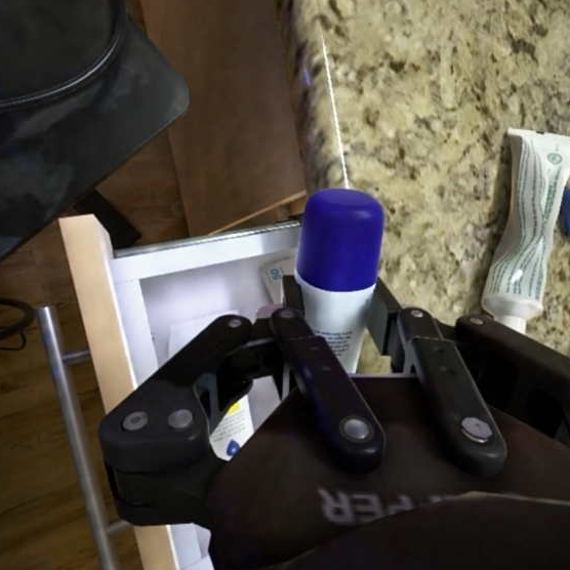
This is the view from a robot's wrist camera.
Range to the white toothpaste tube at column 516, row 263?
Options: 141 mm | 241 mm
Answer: 241 mm
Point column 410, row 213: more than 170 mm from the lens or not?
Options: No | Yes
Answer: Yes
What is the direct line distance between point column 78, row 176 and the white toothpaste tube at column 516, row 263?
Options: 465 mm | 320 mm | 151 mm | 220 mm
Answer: 320 mm
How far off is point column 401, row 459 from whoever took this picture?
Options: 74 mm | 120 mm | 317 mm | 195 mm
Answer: 74 mm
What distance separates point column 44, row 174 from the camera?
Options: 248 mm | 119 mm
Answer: 248 mm
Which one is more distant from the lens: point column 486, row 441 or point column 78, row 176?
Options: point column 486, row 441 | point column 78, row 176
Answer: point column 78, row 176
